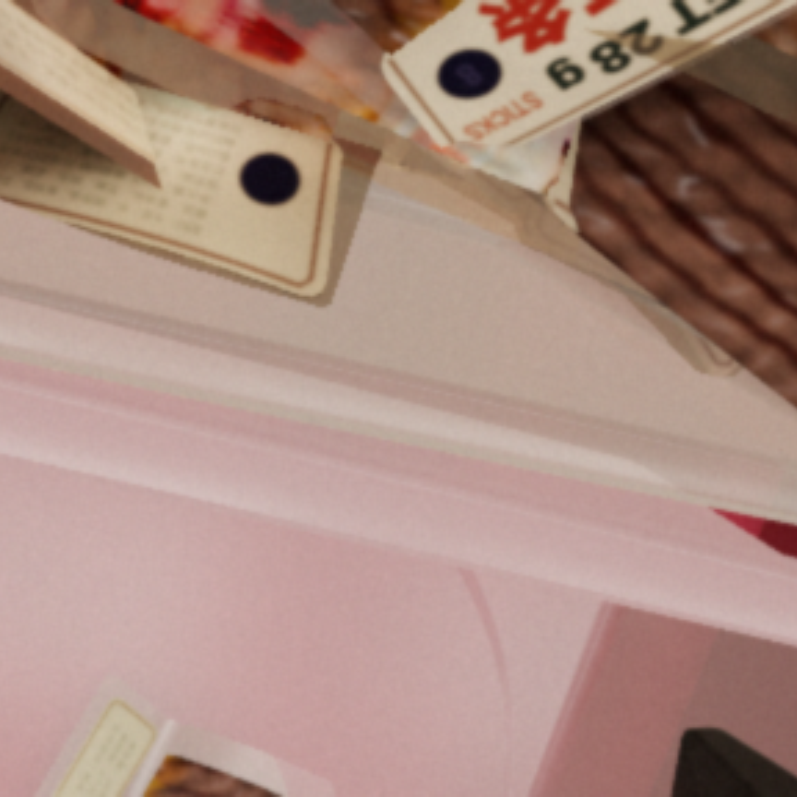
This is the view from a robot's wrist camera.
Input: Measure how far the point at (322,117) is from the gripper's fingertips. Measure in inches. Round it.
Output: 6
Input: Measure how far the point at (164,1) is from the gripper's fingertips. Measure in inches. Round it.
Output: 6
